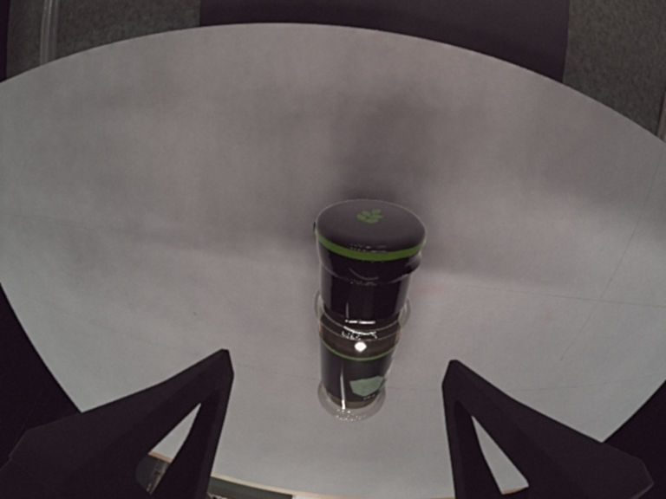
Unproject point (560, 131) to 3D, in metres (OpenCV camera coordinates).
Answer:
(0.101, -0.053, 0.104)

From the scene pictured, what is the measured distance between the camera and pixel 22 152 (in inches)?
5.02

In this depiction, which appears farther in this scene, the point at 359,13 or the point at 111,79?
the point at 359,13

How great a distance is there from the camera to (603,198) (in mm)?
115

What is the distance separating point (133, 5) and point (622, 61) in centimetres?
132.9

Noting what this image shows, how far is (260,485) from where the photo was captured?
1.315 feet

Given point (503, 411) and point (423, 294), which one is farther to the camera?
point (423, 294)

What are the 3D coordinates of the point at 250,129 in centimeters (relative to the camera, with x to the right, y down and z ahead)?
(-3.5, -5.0, 11.9)

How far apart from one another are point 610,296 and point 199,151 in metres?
0.254

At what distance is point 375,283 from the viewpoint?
0.336 ft

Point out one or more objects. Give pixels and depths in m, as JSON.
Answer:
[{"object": "dark cylindrical container", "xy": [352, 277], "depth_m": 0.102}]

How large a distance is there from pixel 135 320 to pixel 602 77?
3.412 ft

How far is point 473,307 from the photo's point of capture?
6.08 inches

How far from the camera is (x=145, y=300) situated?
0.175 m

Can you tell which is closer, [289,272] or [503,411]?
[503,411]

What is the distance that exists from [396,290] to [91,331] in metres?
0.260

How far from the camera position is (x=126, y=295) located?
0.578 feet

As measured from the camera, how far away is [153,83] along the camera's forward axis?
0.110 m
